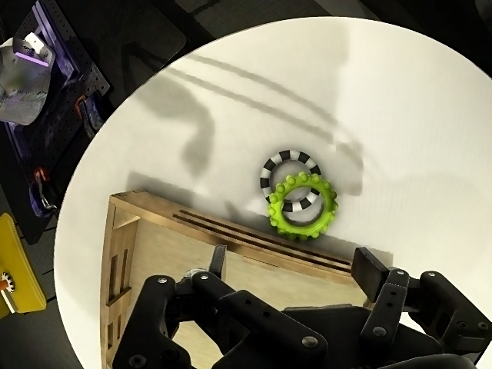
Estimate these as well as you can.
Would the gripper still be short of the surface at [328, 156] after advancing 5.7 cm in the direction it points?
Yes.

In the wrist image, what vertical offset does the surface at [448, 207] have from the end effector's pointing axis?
0.6 cm up.

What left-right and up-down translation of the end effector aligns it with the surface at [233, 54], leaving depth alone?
4.4 cm left, 16.0 cm up.

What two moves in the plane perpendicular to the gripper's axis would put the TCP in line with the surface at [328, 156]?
5.1 cm right, 5.5 cm up.

